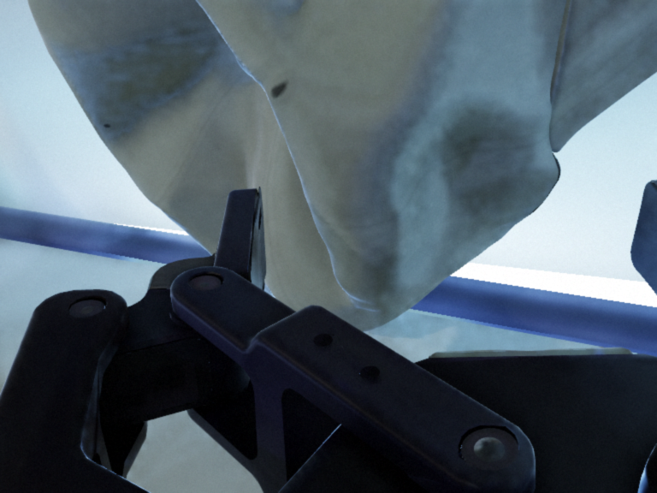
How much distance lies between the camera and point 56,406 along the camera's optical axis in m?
0.09

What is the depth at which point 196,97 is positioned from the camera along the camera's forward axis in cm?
24.8

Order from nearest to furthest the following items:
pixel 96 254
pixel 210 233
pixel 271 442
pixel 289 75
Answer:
1. pixel 271 442
2. pixel 289 75
3. pixel 210 233
4. pixel 96 254

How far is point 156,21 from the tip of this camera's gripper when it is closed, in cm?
10.8

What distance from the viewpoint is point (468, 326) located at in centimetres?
26.5

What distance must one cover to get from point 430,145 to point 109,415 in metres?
0.10

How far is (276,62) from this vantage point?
5.89 inches

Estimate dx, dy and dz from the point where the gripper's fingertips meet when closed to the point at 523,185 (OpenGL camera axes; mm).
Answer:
(24, 4, -15)

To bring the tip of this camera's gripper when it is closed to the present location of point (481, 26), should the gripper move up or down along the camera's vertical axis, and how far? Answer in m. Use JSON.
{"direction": "up", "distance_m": 0.035}

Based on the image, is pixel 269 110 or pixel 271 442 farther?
pixel 269 110

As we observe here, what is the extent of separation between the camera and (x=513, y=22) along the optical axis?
0.16 metres

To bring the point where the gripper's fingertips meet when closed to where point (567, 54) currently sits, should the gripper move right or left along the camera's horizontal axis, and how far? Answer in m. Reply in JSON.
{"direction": "right", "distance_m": 0.028}

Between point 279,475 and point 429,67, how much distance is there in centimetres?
8.8

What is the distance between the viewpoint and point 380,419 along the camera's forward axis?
3.25 inches

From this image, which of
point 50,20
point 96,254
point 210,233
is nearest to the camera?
point 50,20

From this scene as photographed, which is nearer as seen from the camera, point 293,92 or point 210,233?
point 293,92

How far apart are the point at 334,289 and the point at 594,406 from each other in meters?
0.13

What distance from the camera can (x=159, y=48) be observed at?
0.23m

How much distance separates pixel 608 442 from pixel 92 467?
0.06 m

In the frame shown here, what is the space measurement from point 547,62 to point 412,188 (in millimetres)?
43

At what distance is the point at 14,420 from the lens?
0.09 metres

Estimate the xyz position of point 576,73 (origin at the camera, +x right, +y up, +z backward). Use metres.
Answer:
(0.059, 0.042, -0.170)

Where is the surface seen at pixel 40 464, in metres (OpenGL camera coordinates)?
(-0.034, -0.025, -0.083)

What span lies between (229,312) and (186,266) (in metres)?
0.03

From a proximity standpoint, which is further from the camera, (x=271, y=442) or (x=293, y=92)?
(x=293, y=92)

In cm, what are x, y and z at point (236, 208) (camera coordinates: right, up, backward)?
(-1.9, 0.8, -14.7)

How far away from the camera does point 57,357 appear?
0.10 meters
